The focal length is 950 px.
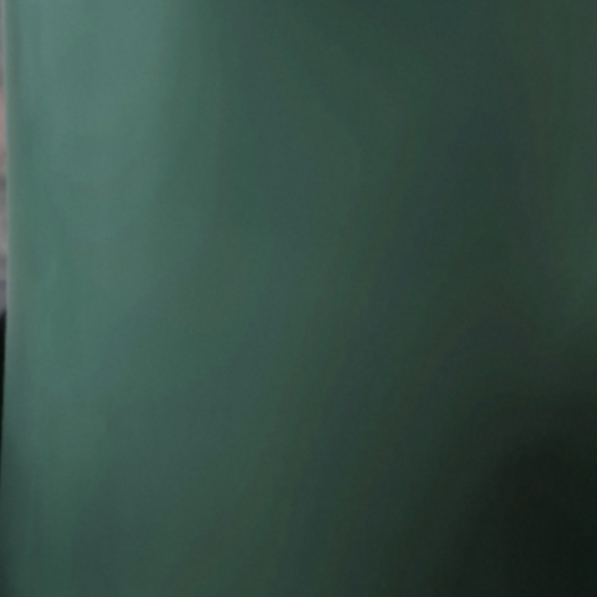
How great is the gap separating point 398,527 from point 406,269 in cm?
1.8

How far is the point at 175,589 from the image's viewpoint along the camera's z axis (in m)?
0.064

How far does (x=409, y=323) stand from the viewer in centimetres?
6.2

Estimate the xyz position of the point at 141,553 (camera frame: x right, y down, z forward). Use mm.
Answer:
(-11, 17, 64)

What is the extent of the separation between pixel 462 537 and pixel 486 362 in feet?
0.040

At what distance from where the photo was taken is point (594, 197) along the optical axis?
62 mm

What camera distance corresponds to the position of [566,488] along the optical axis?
0.066 meters

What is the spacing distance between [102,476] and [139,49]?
0.093 ft

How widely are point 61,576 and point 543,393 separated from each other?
3.5cm

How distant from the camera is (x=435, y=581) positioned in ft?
0.215

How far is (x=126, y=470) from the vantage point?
0.207ft

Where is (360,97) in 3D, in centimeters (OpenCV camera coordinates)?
(0.4, -1.2, 5.8)

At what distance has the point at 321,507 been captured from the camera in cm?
6.4

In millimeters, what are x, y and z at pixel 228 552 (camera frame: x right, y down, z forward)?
(-5, 17, 64)

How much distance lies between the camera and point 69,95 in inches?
2.37

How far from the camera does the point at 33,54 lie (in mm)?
62

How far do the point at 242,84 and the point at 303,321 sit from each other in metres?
0.015
